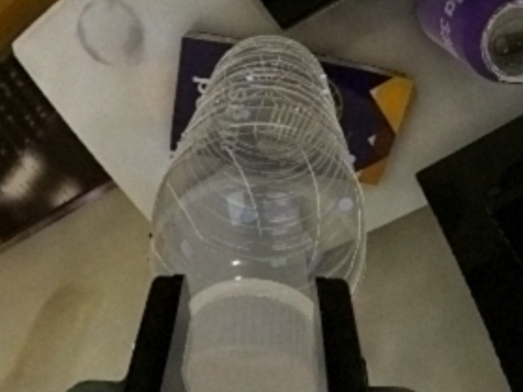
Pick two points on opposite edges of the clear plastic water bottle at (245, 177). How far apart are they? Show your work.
Actual size ≈ 5.3 cm
Edges: (164, 174), (360, 183)
Size in the image = √((360 - 164)² + (183 - 174)²) = 196 px
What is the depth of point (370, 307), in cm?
45.1
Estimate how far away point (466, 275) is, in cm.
25.9
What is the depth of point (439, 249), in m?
0.462
